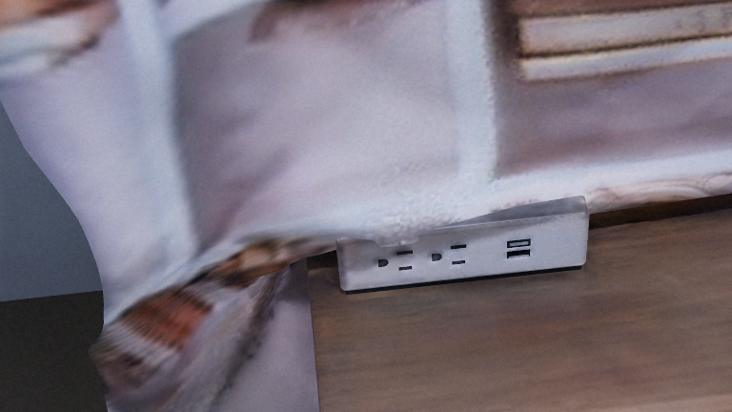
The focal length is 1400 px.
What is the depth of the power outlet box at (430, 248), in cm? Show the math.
Real size ≈ 13.8 cm
Edges: (337, 259), (587, 231)
Size in pixels = √((587 − 337)² + (259 − 231)²) = 252 px
Depth = focal length × real size ÷ size in pixels = 1400 × 13.8 ÷ 252 = 76.7 cm
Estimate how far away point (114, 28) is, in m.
0.602
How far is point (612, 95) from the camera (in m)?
0.732
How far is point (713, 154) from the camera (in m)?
0.766
